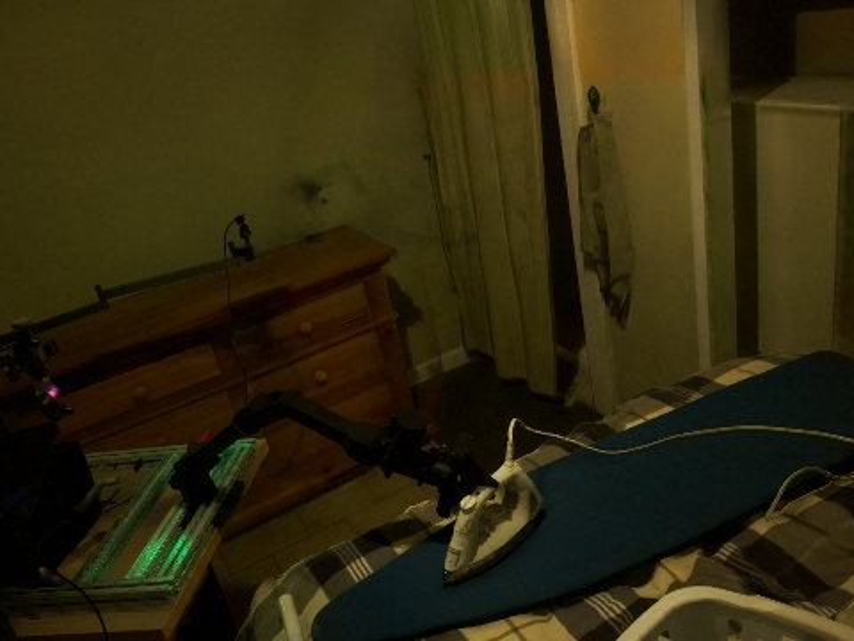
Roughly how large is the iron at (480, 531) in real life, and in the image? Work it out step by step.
Actual size ≈ 22.7 cm
Endpoints: (444, 563), (534, 486)
Size in the image = sqrt((534 - 444)^2 + (563 - 486)^2) = 118 px
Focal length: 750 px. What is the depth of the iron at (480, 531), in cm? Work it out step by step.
Distance = focal length * actual size / size in the image = 750 * 22.7 / 118 = 144.3 cm
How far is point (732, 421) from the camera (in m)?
1.634
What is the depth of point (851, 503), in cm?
138.7
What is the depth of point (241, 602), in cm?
245.7
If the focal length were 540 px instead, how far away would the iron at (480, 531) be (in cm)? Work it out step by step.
Distance = focal length * actual size / size in the image = 540 * 22.7 / 118 = 103.9 cm
